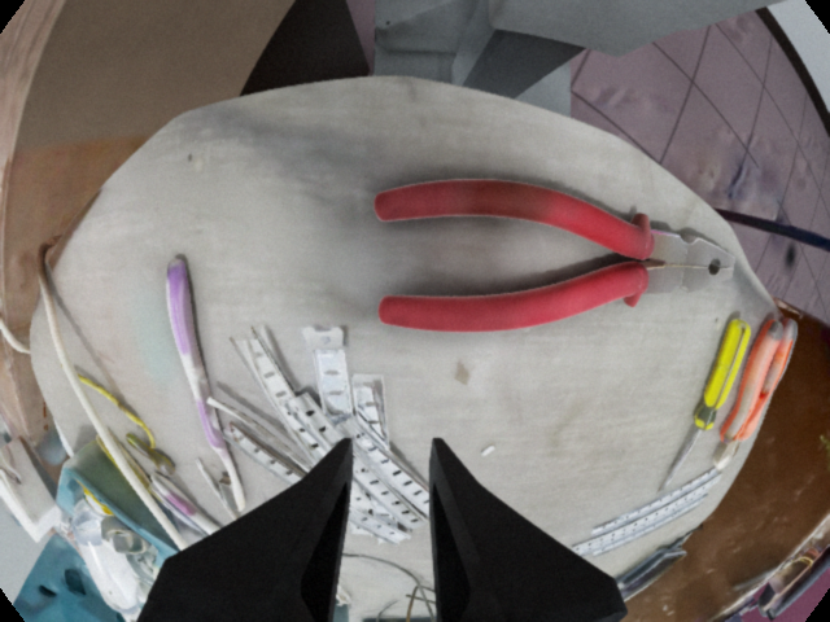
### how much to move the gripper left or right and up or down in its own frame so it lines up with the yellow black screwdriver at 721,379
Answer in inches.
8.9 in right, 0.9 in down

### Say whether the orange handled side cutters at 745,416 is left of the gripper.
no

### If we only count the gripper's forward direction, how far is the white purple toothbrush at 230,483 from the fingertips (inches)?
2.2 in

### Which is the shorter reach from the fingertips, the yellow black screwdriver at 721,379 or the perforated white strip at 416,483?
the perforated white strip

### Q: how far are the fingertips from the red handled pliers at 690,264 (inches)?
6.9 in

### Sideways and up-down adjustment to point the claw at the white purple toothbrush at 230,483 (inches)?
4.7 in left, 3.9 in down

